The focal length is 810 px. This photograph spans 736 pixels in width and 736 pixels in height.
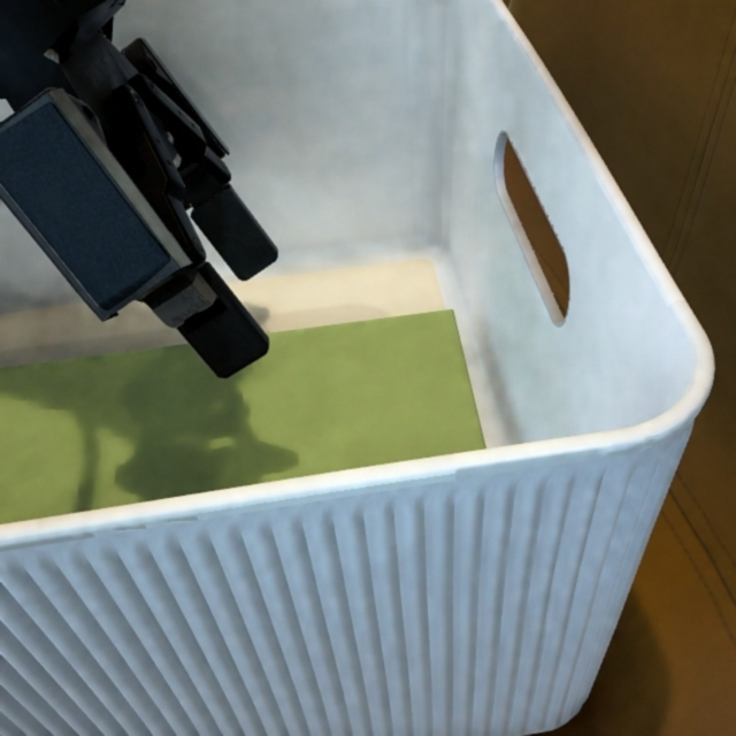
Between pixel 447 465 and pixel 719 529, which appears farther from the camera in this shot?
pixel 719 529

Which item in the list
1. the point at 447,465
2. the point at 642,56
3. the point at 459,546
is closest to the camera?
the point at 447,465

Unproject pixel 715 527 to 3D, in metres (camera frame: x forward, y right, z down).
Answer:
(0.278, 0.120, 0.055)

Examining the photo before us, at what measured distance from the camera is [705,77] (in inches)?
11.17

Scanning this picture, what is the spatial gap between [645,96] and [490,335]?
0.381 ft

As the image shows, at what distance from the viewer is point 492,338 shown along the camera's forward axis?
0.36 metres

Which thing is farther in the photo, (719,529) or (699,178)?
(699,178)

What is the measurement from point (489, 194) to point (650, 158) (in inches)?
2.59

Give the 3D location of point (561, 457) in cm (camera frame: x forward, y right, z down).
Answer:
(15.5, 3.7, 1.7)

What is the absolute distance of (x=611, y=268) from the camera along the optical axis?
0.21 meters

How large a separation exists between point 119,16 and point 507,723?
1.085 ft

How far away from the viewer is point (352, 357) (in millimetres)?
356

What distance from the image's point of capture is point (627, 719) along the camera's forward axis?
25.7cm

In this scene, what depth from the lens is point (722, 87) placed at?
0.28 m

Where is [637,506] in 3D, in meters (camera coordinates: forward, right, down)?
(0.174, 0.058, 0.030)

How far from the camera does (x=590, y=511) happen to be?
171mm

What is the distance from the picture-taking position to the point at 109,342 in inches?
16.85

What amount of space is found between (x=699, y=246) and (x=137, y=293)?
204mm

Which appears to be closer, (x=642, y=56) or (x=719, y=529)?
(x=719, y=529)

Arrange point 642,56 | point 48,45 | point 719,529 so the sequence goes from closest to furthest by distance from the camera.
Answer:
point 48,45 → point 719,529 → point 642,56

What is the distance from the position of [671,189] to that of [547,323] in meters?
0.09

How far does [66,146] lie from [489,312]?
0.20 m

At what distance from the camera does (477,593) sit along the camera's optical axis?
0.20 meters
